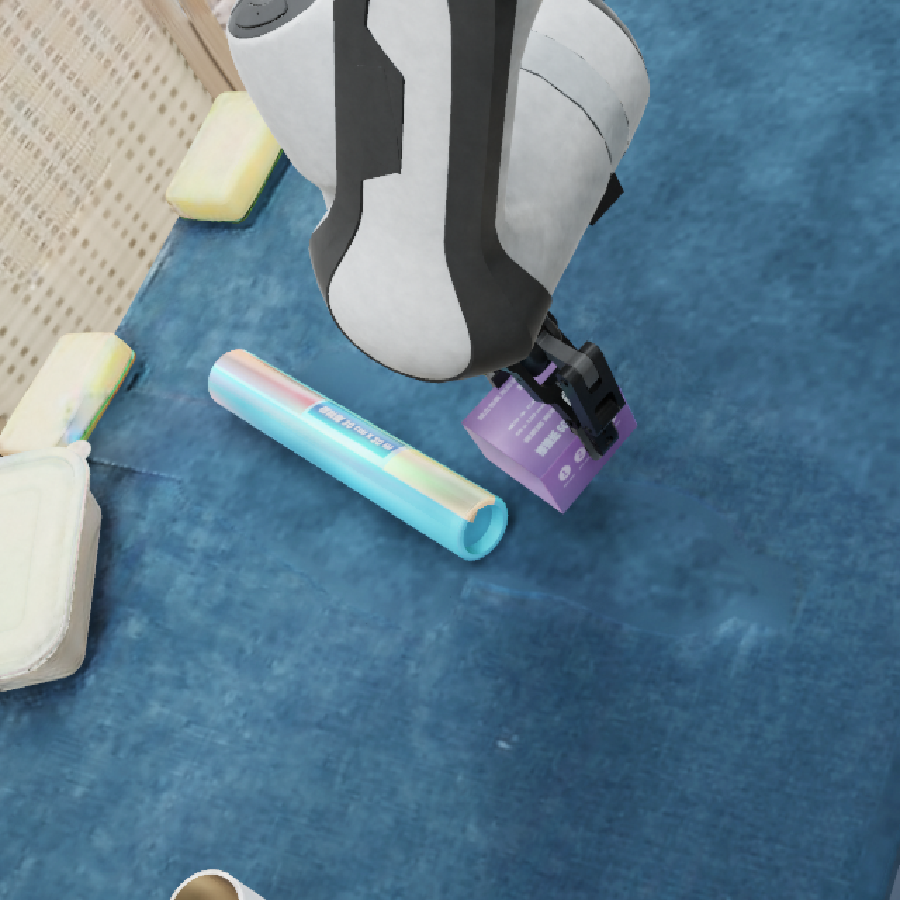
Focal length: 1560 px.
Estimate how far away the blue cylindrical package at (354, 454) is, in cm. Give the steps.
True span ≈ 4.3 cm
Edge pixels: (340, 480), (373, 424)
Apparent span = √((373 - 340)² + (480 - 424)²) = 65 px
Distance from the camera = focal length × true span / apparent span = 1560 × 4.3 / 65 = 103.2 cm
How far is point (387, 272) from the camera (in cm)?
59.7
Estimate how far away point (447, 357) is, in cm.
62.2
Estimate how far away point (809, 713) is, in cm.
84.2
